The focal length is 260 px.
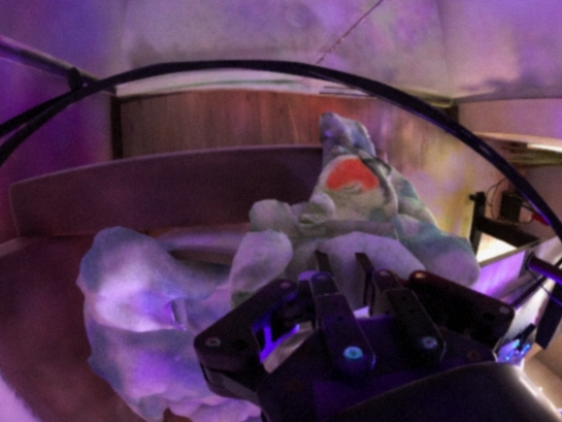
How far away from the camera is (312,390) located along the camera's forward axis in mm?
60

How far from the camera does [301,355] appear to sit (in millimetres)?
75

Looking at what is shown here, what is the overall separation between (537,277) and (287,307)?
2.703ft

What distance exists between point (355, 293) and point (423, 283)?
4.7 centimetres

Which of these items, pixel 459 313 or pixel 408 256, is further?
pixel 408 256

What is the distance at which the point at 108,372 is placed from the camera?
0.804 feet

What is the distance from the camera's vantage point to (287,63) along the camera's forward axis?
0.091 m

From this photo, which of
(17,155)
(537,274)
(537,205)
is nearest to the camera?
(537,205)

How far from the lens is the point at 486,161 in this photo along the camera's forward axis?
1.184 m

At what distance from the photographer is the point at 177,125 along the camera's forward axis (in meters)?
0.935

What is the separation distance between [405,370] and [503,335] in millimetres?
55

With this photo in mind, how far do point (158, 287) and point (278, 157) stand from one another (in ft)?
0.731

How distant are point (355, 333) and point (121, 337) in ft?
1.127

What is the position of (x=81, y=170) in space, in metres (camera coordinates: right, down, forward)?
(-0.304, -0.062, 0.308)

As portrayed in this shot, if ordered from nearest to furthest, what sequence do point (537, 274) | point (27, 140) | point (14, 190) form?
point (14, 190) → point (27, 140) → point (537, 274)

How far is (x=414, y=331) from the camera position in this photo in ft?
0.231

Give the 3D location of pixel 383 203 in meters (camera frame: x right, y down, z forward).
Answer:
(0.095, -0.007, 0.226)

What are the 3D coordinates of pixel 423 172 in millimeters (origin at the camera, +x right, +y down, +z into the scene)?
(708, -194, 1137)

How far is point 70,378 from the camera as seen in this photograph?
0.279 meters

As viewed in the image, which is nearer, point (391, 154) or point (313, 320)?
point (313, 320)

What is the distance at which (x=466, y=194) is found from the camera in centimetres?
121.4

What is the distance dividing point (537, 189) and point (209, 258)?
1.845m

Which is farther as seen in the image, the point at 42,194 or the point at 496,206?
the point at 496,206
